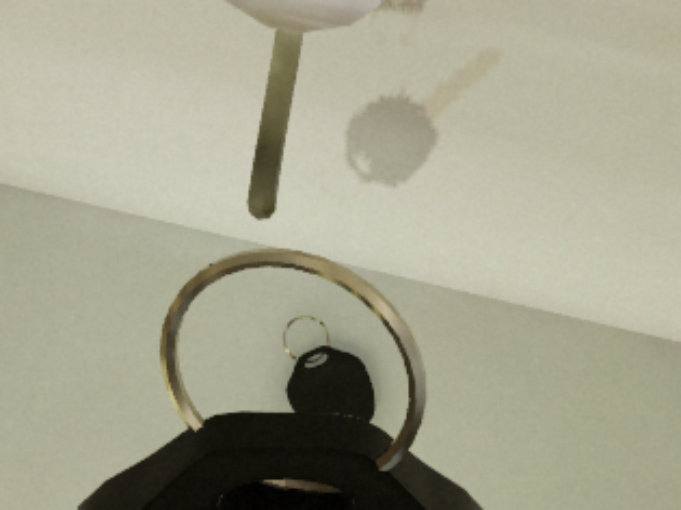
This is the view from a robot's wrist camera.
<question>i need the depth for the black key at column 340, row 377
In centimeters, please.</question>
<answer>~63.9cm</answer>
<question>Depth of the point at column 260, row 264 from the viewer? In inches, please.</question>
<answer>~4.3in</answer>
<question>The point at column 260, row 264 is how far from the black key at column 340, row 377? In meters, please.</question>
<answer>~0.531m</answer>
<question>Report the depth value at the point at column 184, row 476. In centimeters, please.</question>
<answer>~11.4cm</answer>
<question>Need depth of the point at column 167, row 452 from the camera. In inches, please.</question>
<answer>~4.6in</answer>
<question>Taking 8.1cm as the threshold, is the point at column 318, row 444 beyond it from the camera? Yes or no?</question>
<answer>Yes</answer>
